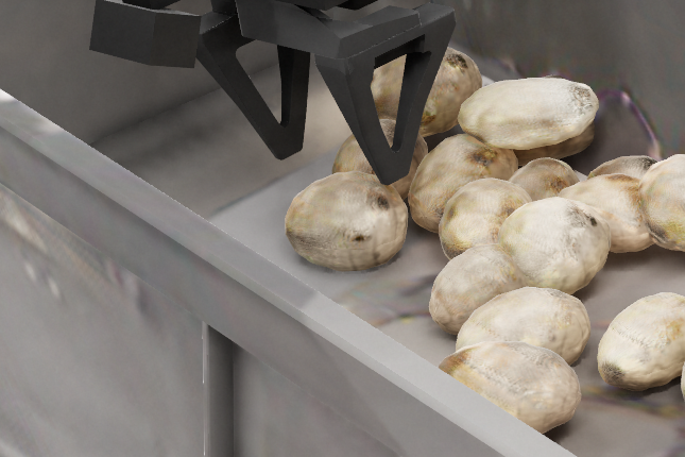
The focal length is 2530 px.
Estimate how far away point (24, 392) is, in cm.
93.3
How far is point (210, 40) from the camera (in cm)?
113.1
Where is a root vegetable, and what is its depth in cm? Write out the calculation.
Location: (348, 240)
Opposite edges: (284, 221), (407, 221)
Span in the image = 407 - 284 = 123 px
True span ≈ 5.6 cm
Distance from the camera = focal length · true span / span in the image = 2530 · 5.6 / 123 = 115.2 cm
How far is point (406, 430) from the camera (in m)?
0.72
